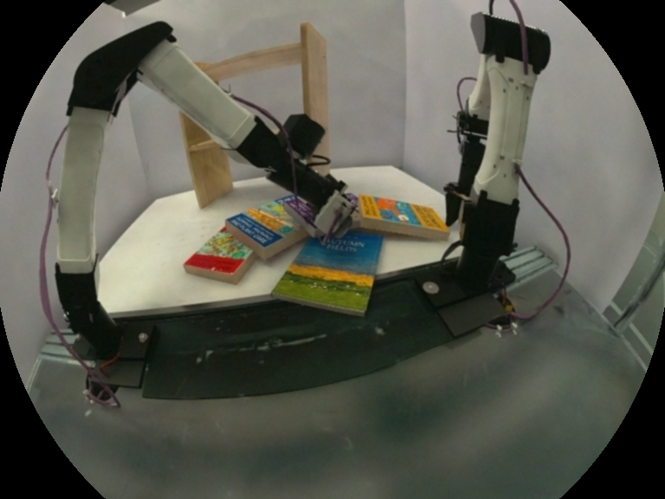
The depth of the red book at 222,249 is 0.423 m.
The depth of the surface at 411,221 is 0.465 m.
The depth of the blue book at 255,233 is 0.417 m.
The depth of the surface at 472,249 is 0.303 m.
The depth of the surface at 261,292 is 0.359 m.
The depth of the surface at 258,405 is 0.204 m.
Of the surface at 107,275 and the surface at 510,333, the camera is farther from the surface at 107,275.
